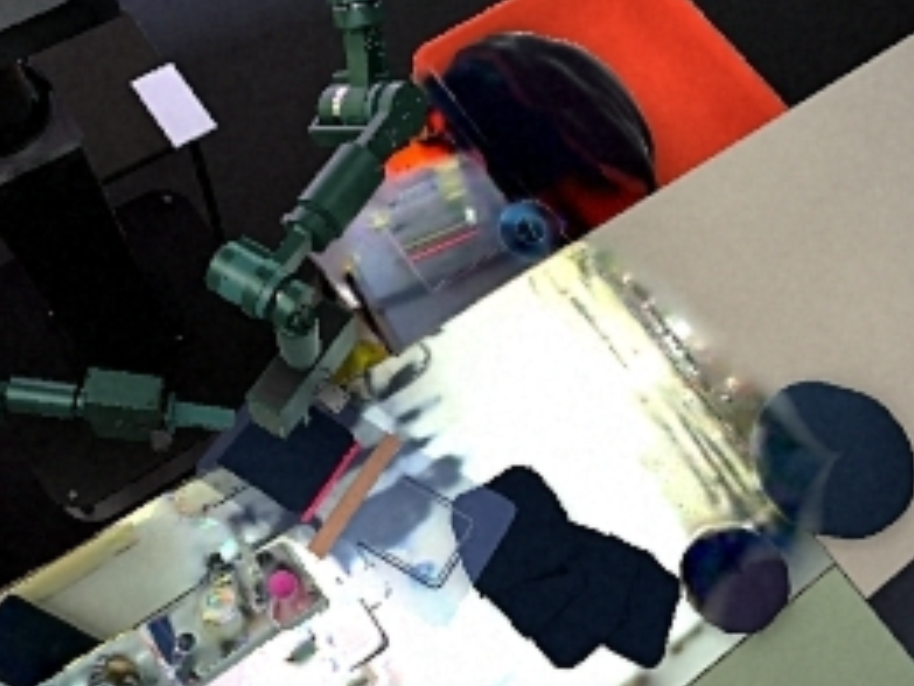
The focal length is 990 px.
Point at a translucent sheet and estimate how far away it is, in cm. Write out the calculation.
Position in the image: (414, 523)
Opposite edges: (316, 556), (389, 434)
Apparent size = √((389 − 316)² + (556 − 434)²) = 142 px
Physical size ≈ 18.3 cm
Depth = focal length × physical size ÷ apparent size = 990 × 18.3 ÷ 142 = 127.6 cm
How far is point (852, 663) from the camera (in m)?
1.28
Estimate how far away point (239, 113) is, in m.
2.39
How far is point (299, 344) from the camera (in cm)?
103.7
